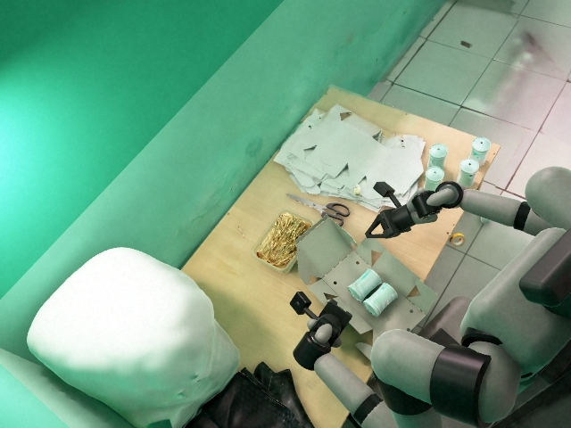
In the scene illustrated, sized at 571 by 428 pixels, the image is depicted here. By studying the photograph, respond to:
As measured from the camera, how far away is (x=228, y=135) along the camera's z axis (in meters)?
1.356

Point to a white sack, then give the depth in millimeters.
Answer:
(181, 359), 937 millimeters

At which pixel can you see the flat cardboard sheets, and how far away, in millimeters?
[348, 144], 1559 millimeters

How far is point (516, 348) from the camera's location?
614mm

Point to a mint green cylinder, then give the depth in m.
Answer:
(385, 297), 1.252 m

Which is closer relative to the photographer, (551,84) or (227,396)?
(227,396)

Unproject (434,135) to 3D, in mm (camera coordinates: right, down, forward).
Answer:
(474, -249, 1555)

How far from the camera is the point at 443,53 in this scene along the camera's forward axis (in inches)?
85.11

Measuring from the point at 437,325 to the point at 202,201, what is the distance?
0.743 meters

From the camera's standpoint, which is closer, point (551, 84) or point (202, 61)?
point (202, 61)

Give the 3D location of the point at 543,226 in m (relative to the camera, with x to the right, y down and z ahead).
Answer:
(0.539, 0.025, 1.016)

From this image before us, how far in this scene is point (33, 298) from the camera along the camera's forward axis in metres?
1.015

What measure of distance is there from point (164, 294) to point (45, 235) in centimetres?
26.9

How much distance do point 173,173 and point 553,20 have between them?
190.7 centimetres

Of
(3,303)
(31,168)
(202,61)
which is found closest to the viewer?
(31,168)

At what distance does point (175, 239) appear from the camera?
135.4 centimetres

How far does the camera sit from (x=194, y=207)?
136.7cm

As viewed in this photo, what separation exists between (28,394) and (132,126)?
550 millimetres

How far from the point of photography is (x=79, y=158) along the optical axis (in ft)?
3.155

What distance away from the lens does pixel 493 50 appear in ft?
6.972
